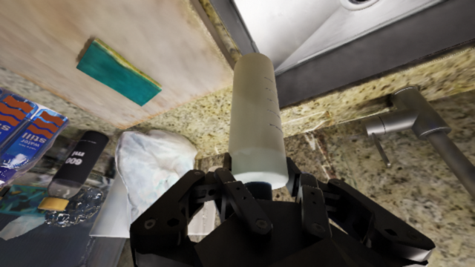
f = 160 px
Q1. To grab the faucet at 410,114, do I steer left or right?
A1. right

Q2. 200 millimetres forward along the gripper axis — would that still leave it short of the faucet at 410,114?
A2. no

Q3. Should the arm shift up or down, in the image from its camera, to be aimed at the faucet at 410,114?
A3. up

